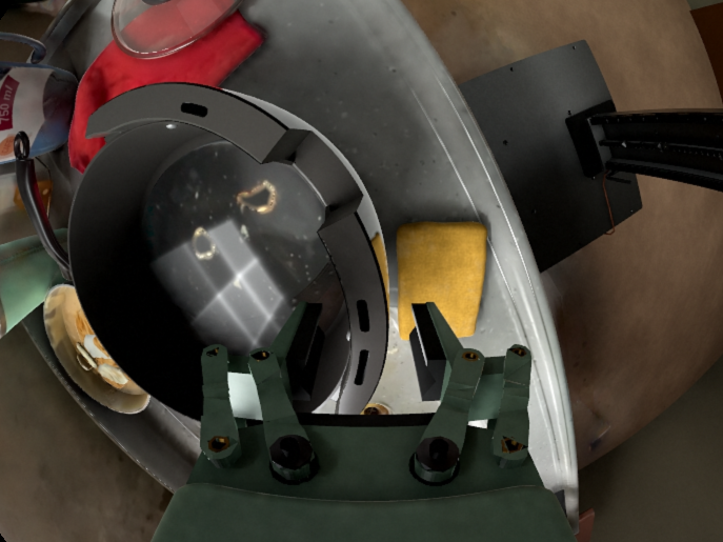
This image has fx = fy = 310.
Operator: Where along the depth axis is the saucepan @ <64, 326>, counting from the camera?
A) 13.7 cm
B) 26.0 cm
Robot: B
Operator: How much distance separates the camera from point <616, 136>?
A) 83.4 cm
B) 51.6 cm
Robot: B
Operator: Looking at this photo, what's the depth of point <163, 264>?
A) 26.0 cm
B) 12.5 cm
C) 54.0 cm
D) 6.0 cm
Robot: A
